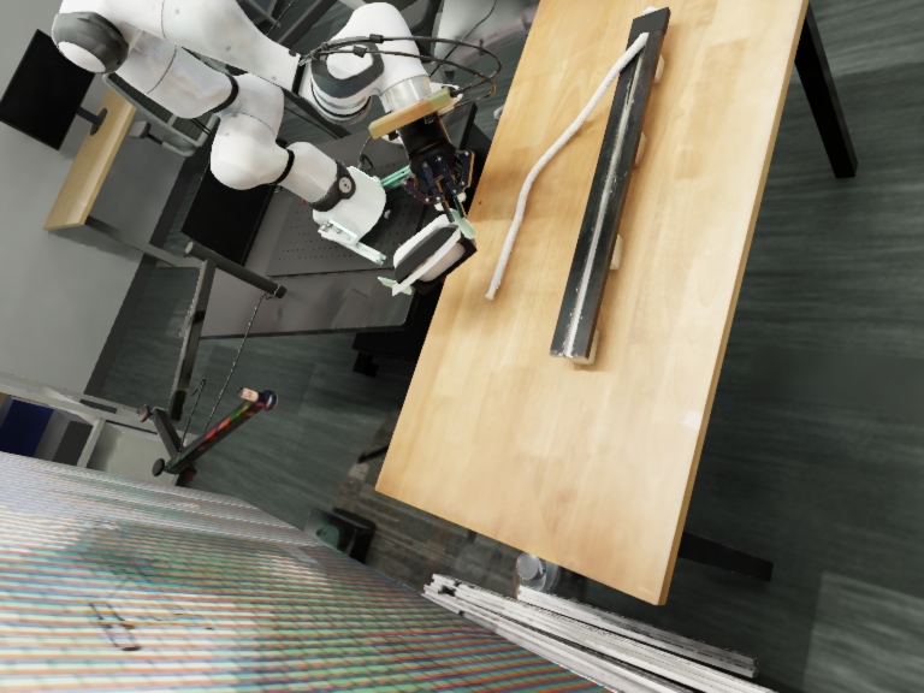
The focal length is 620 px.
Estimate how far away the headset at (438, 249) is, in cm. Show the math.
True size: about 18.3 cm
Opposite edges: (392, 287), (470, 223)
Apparent size = sqrt((470 - 392)^2 + (287 - 223)^2) = 101 px
Distance from the camera = focal length * true size / apparent size = 620 * 18.3 / 101 = 112.3 cm
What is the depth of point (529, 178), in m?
1.237
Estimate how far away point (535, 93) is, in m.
1.346
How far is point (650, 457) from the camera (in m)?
0.901
